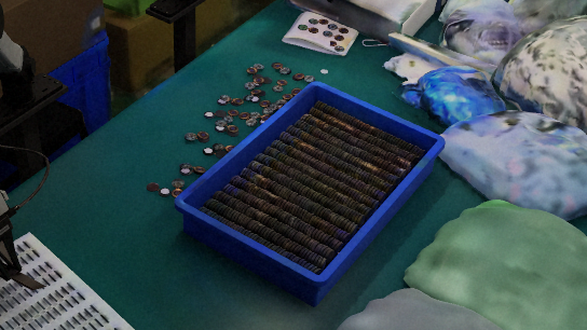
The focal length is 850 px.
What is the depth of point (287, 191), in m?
1.56
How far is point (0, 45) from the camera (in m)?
1.56
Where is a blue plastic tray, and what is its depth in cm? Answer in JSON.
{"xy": [227, 169], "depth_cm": 158.6}
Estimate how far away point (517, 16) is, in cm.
197.2
